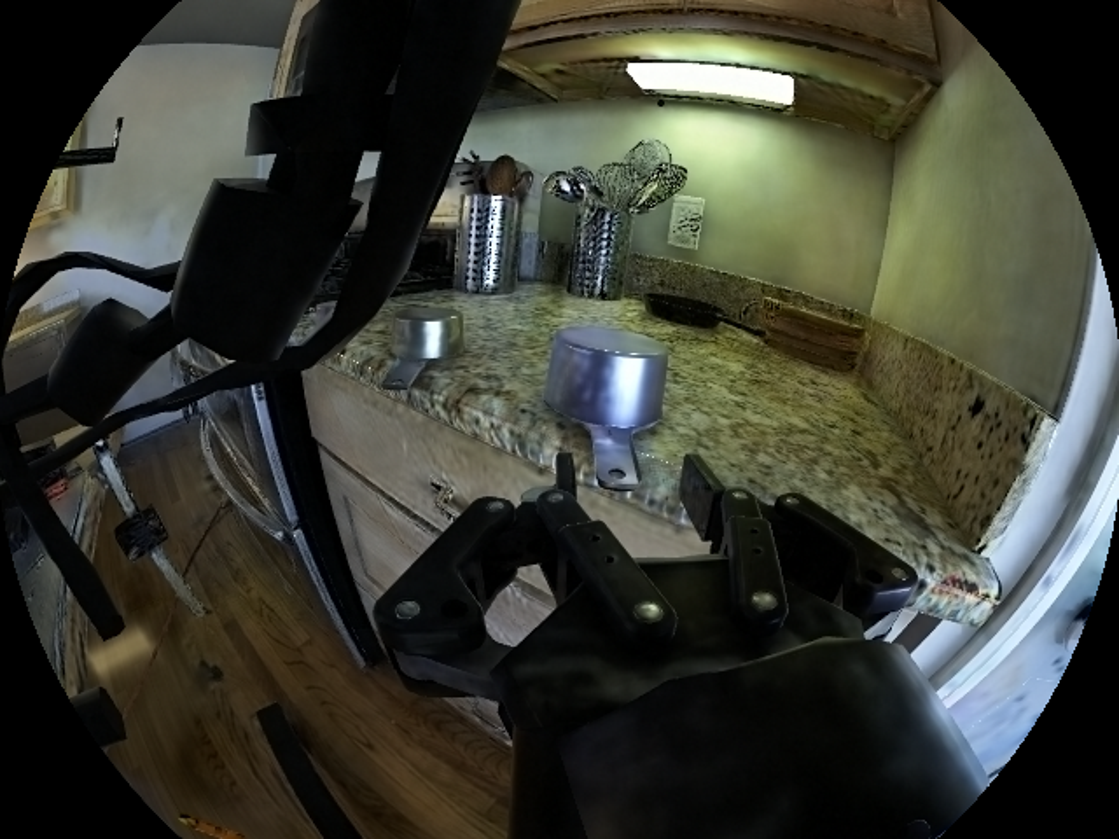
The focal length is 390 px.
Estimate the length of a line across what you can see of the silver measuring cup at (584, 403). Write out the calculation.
Actual size ≈ 8.1 cm
Endpoints: (542, 395), (660, 419)
Apparent size = √((660 - 542)² + (419 - 395)²) = 120 px
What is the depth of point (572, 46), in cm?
47.4
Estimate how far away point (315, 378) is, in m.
0.42
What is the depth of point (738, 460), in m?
0.22
